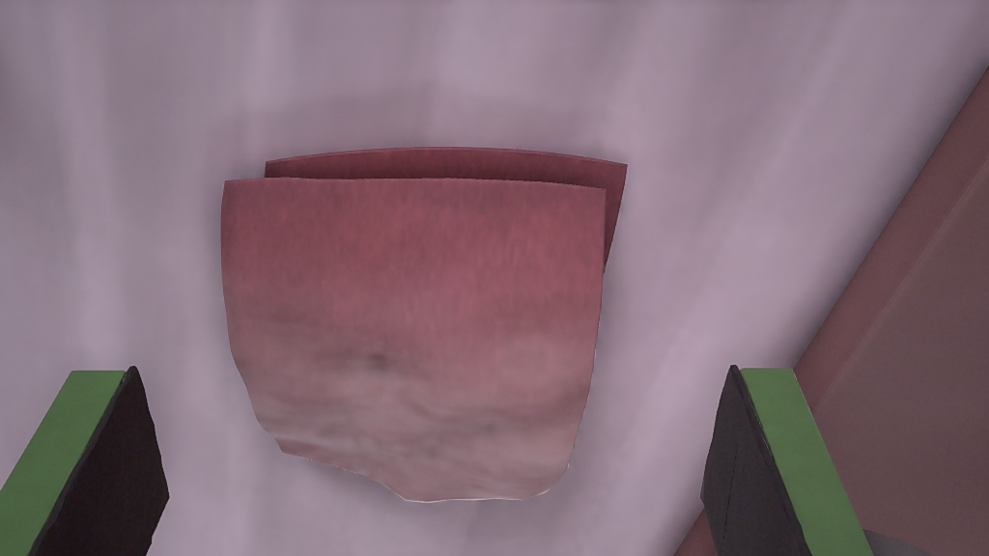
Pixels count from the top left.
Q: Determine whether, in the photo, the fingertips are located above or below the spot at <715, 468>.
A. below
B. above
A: B.
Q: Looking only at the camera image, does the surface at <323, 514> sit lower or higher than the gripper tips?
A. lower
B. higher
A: A.
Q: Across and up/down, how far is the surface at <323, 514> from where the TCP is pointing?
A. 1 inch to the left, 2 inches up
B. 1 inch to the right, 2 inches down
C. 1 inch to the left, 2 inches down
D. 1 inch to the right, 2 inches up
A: C.
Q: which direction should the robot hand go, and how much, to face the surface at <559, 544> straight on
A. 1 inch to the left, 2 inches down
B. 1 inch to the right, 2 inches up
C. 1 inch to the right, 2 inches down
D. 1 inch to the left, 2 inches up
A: C.
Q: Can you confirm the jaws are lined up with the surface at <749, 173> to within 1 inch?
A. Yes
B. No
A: B.
